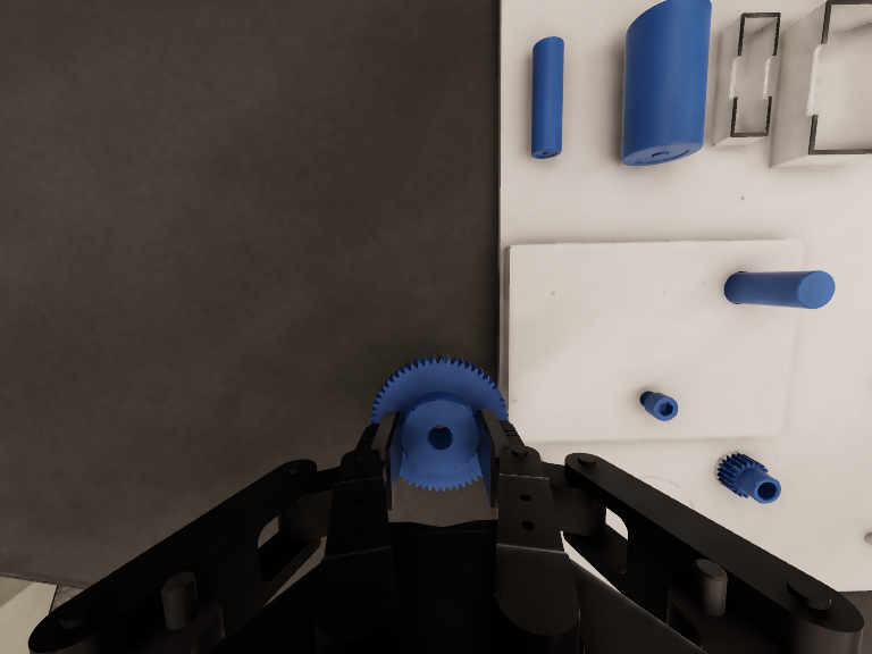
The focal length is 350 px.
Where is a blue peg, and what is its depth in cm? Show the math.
Pixel: (773, 294)
Edge pixels: (779, 271), (779, 306)
Apparent size = 306 - 271 = 35 px
Physical size ~ 1.5 cm
Distance = focal length * physical size / apparent size = 350 * 1.5 / 35 = 15.0 cm
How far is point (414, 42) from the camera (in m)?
0.181
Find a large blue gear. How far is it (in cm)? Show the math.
Pixel: (455, 387)
Edge pixels: (411, 363), (473, 478)
Apparent size = sqrt((473 - 411)**2 + (478 - 363)**2) = 131 px
Physical size ~ 6.1 cm
Distance = focal length * physical size / apparent size = 350 * 6.1 / 131 = 16.3 cm
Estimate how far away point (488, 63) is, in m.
0.182
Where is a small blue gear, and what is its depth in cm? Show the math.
Pixel: (754, 483)
Edge pixels: (739, 495), (759, 462)
Apparent size = sqrt((759 - 739)**2 + (495 - 462)**2) = 39 px
Physical size ~ 2.2 cm
Distance = focal length * physical size / apparent size = 350 * 2.2 / 39 = 19.7 cm
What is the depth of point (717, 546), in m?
0.069
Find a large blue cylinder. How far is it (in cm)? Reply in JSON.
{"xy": [657, 42], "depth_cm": 15.0}
